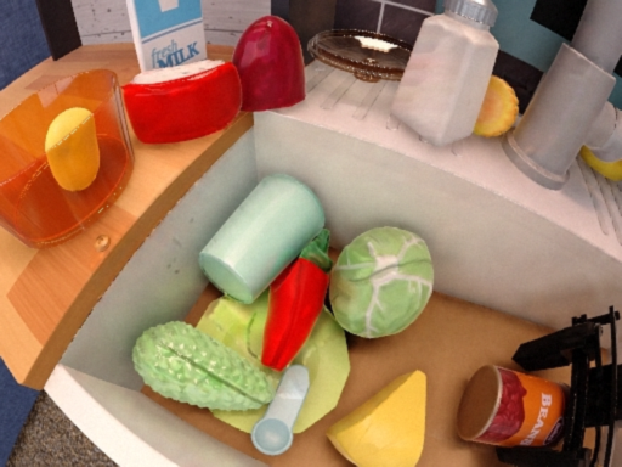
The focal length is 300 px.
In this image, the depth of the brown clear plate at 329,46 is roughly 17 cm.
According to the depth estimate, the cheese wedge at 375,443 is 10 cm from the camera.
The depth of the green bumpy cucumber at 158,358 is 11 cm.
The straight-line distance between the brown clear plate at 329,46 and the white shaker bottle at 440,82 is 9 cm.
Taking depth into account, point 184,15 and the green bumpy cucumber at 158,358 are 17 cm apart.
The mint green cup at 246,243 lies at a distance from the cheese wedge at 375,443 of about 11 cm.
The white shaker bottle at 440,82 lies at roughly 11 cm from the camera.
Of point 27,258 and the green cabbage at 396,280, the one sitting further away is the green cabbage at 396,280.
